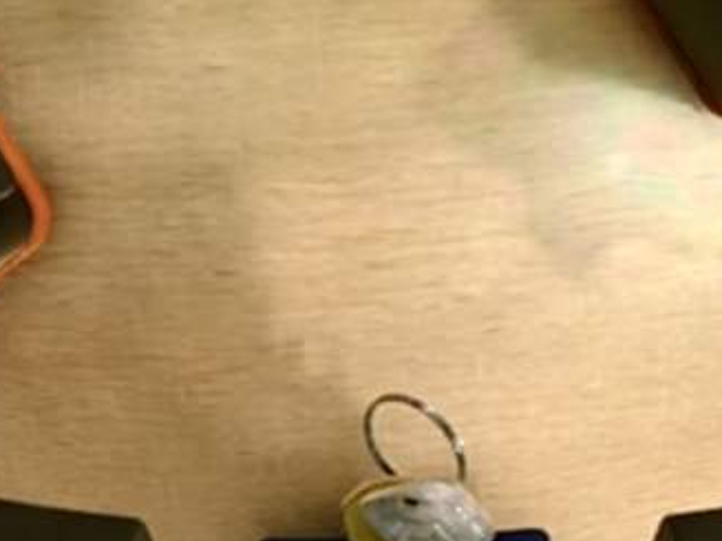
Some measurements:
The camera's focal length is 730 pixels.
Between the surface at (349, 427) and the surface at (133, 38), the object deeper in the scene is the surface at (349, 427).
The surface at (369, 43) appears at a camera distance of 16 cm.
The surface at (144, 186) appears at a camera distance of 16 cm.
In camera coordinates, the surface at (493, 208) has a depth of 17 cm.
